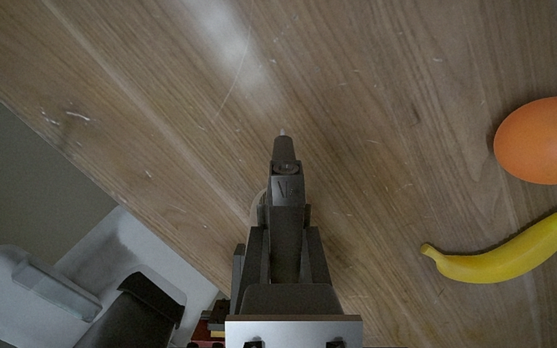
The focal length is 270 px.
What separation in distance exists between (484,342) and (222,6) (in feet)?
2.15

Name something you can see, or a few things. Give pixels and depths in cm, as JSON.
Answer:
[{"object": "banana", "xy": [485, 269], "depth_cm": 33.1}]

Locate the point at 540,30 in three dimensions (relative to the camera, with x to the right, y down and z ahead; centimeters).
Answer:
(22.0, -12.1, 22.2)

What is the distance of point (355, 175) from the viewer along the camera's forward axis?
0.29 m

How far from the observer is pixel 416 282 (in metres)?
0.39

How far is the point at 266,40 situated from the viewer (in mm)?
225

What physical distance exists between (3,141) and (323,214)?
1.58 meters

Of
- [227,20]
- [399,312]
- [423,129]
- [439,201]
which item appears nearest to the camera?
[227,20]

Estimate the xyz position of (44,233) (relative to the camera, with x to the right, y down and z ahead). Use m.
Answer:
(-1.313, 0.332, 1.490)

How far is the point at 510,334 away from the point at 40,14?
76.4 cm

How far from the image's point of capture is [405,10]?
215 mm

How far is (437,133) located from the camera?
0.884ft

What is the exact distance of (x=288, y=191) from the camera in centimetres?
10.6

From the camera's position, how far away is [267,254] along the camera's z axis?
0.401 ft

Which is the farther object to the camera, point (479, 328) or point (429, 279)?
point (479, 328)

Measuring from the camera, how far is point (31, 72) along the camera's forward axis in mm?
237

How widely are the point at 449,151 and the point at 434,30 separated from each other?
123 millimetres

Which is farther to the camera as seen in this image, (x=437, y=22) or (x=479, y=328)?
(x=479, y=328)
